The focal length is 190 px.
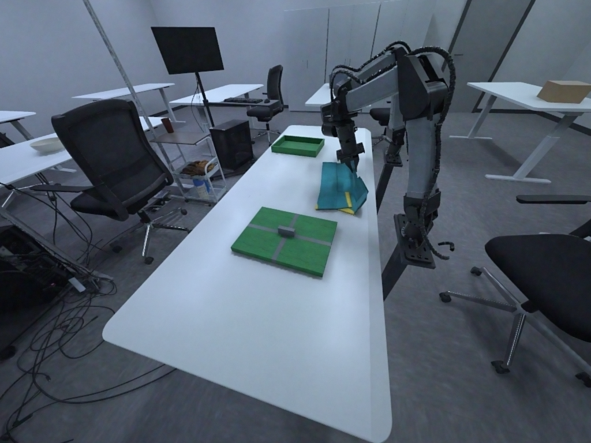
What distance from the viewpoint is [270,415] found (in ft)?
2.842

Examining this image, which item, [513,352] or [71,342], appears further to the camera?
[71,342]

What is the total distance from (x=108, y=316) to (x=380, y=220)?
7.211ft

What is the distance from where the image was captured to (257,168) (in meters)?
1.024

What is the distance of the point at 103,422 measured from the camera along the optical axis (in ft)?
2.850

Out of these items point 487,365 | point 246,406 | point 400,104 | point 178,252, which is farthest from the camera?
point 487,365

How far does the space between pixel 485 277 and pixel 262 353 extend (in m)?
1.700

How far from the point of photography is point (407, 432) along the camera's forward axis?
814 mm

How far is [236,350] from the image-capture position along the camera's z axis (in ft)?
1.323

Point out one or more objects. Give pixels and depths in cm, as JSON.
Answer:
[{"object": "box", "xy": [299, 149], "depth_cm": 109.6}, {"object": "lid", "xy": [272, 232], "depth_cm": 63.1}]

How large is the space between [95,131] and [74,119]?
0.107 m

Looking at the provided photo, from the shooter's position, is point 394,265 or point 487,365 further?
point 487,365

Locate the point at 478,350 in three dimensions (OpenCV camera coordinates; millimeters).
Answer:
(997, 702, 1020)

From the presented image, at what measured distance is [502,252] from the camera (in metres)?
0.870

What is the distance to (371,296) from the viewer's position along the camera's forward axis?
48.5 centimetres

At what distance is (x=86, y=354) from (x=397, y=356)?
1.738 meters

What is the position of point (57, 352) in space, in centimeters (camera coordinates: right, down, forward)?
(-137.6, 75.5, 108.4)

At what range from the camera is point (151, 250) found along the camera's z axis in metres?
1.622
